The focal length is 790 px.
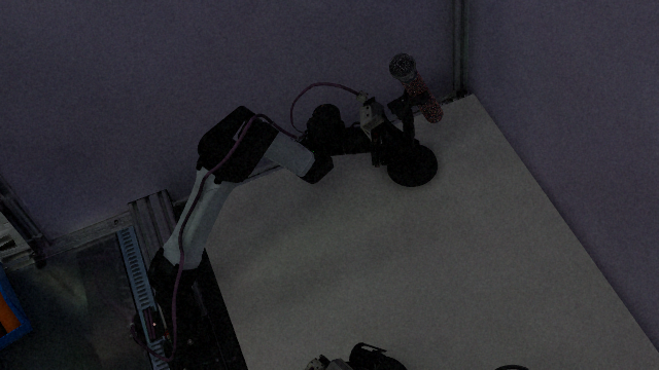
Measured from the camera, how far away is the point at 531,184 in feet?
5.50

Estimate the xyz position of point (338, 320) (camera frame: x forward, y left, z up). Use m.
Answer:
(1.553, -0.017, -0.266)

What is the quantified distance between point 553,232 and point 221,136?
695 mm

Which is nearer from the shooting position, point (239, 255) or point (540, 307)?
point (540, 307)

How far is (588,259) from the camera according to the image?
155.7 cm

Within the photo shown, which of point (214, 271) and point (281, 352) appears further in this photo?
point (214, 271)

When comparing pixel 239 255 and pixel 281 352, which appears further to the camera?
pixel 239 255

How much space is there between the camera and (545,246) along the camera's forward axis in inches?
62.49

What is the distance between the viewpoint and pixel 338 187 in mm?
1741

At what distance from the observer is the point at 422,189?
5.603 feet

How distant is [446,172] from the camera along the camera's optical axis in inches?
67.97

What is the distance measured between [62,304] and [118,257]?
0.15 metres

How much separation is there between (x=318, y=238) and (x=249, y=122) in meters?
0.38

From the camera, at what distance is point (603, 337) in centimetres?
146.0

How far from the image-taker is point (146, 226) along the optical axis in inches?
68.74

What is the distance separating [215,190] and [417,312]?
1.509 ft

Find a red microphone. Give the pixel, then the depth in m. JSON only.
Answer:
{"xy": [407, 66], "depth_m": 1.469}

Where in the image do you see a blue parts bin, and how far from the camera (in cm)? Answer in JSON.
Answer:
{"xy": [19, 312], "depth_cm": 159.2}

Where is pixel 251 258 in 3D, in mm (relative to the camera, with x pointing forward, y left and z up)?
(1664, 163, -155)
